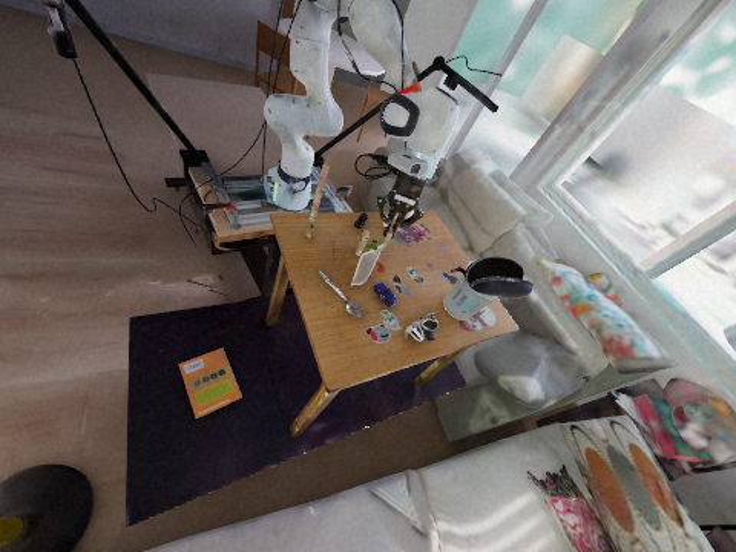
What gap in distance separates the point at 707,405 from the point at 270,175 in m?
2.029

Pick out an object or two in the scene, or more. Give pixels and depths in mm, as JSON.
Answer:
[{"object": "picture book", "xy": [200, 376], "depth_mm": 980}, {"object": "patterned cushion", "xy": [641, 492], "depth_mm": 1063}, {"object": "pink patterned fabric", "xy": [578, 512], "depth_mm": 1106}, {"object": "flowered pillow", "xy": [604, 324], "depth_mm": 1466}]

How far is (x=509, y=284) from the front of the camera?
0.633 m

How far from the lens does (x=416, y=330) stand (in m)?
0.716

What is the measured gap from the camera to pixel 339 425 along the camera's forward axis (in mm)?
1041

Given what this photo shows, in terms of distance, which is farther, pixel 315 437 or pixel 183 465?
pixel 315 437

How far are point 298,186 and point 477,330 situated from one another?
78.7 cm

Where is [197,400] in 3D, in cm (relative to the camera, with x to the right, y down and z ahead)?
(-54.1, 39.7, 93.5)

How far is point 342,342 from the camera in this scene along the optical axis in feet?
2.106

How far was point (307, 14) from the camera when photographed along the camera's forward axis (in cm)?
78.7

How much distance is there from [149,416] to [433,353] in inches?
33.61

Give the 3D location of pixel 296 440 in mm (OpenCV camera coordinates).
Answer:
(-234, 541, 967)

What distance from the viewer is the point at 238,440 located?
35.97 inches

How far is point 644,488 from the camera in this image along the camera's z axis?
1069mm

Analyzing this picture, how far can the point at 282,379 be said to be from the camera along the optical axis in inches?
42.21

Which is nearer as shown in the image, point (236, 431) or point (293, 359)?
point (236, 431)

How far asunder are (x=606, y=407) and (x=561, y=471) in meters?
0.468
